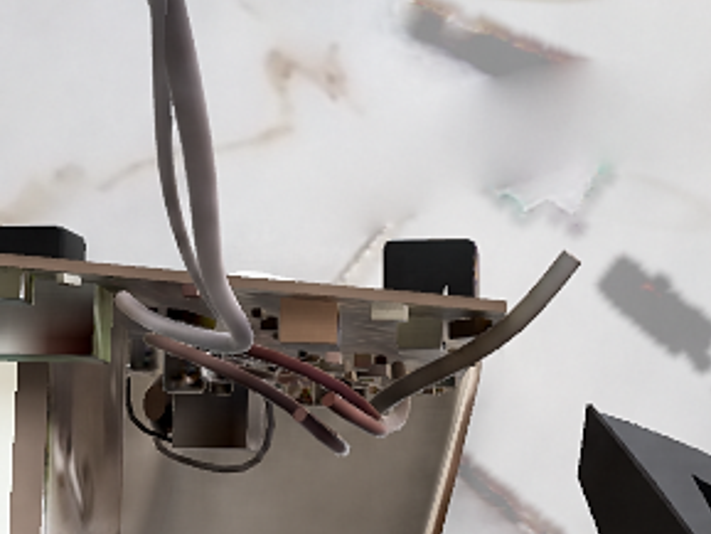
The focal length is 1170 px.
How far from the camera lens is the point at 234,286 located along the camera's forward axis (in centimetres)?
14.7

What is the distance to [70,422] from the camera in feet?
0.573

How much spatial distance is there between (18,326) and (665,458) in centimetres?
8.4

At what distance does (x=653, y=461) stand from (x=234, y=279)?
57 millimetres

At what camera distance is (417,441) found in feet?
1.039

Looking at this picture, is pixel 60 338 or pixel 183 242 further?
pixel 60 338

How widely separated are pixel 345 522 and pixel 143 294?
17.2 cm

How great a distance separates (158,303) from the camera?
0.559ft

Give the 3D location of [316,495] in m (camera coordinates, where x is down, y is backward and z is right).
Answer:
(0.063, -0.318, -0.011)

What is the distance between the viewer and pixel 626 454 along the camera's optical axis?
12.0cm

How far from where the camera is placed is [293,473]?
31.8 centimetres

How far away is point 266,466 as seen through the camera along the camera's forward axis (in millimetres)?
318

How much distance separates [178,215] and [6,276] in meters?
0.062

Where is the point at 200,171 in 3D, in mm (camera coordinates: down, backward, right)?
(-7, -82, -11)

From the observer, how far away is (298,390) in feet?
1.001

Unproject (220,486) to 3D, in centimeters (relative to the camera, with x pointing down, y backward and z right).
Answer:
(6.0, -31.8, -3.7)

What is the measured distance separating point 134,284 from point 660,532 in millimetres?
75

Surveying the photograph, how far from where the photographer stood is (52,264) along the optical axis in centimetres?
14.6

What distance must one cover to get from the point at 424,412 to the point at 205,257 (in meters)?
0.228

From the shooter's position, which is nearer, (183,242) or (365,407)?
(183,242)
